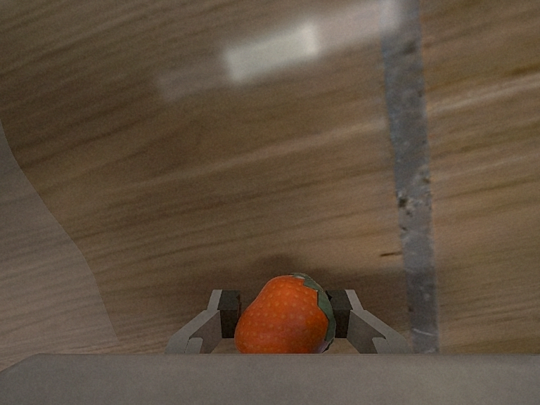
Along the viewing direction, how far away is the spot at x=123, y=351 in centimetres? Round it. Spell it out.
twenty-one centimetres

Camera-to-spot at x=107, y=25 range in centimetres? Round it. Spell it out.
thirteen centimetres

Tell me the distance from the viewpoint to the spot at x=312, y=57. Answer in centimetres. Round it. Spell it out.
thirteen centimetres

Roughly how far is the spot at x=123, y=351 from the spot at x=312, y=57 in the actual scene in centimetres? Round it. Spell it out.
twenty-five centimetres

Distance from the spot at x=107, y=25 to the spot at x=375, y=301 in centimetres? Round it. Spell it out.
twenty-two centimetres

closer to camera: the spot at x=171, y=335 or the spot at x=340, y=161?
the spot at x=340, y=161

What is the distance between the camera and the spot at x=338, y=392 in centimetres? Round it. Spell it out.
eight centimetres

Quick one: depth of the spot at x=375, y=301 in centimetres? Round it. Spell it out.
nineteen centimetres

